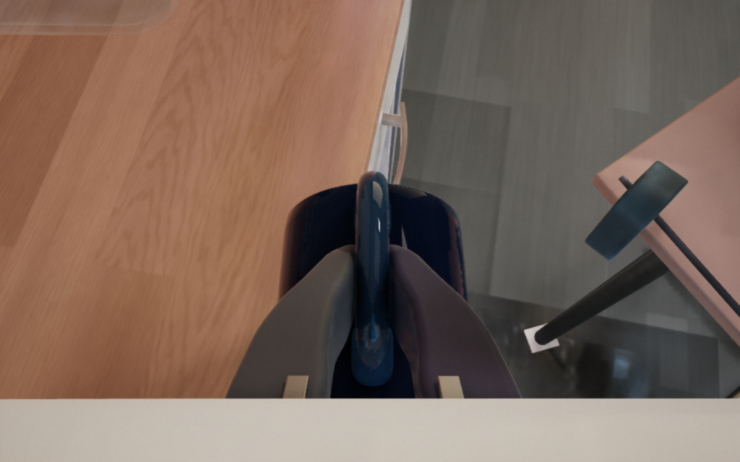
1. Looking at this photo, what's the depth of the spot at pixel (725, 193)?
Around 1.7 feet.
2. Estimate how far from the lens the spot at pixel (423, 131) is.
It's about 4.7 feet away.
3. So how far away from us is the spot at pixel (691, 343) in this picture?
It's about 4.1 feet away.
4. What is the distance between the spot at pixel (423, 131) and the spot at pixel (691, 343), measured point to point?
It's about 2.6 feet.
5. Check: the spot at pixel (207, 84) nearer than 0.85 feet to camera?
No
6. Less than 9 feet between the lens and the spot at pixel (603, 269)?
Yes
